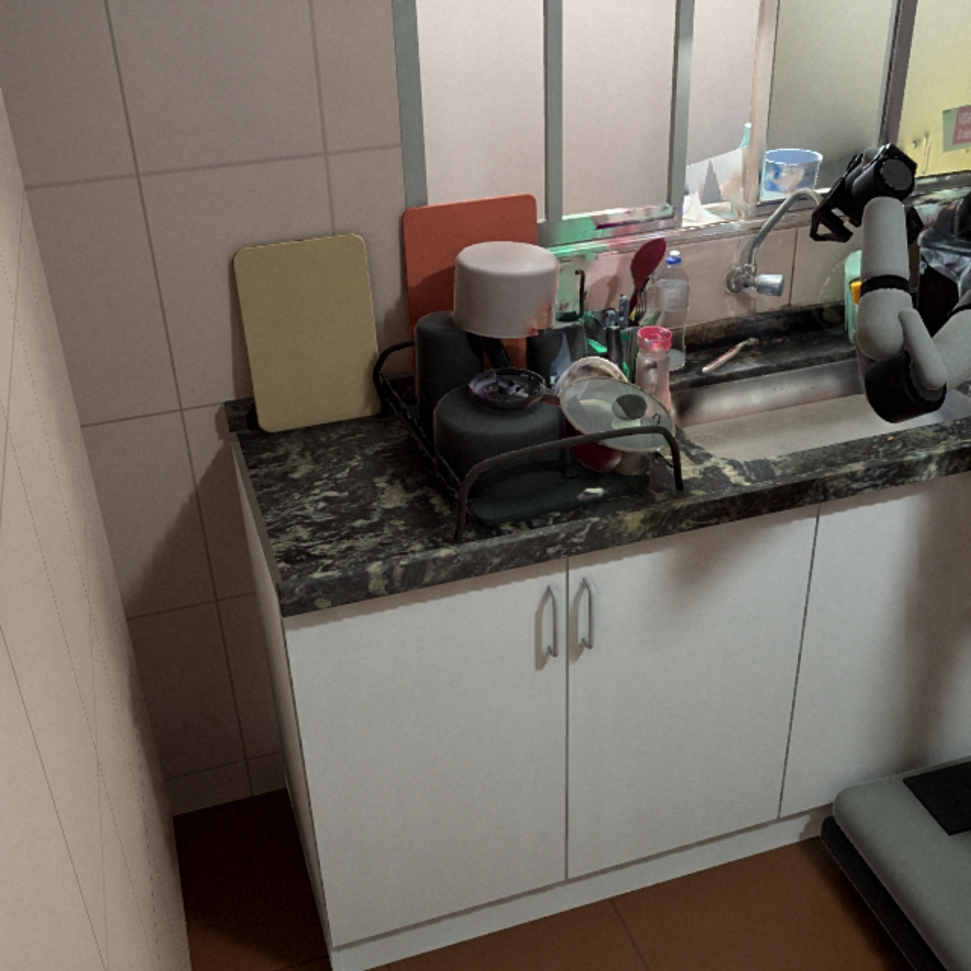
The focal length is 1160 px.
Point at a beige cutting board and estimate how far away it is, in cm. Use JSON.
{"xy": [308, 329], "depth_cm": 203.3}
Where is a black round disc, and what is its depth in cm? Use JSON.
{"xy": [533, 383], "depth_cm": 187.9}
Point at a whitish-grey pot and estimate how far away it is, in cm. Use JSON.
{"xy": [498, 282], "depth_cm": 186.2}
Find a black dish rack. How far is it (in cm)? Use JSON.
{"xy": [496, 512], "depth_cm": 178.6}
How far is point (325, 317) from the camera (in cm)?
203.5
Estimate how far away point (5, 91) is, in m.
1.740
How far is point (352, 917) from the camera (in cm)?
204.4
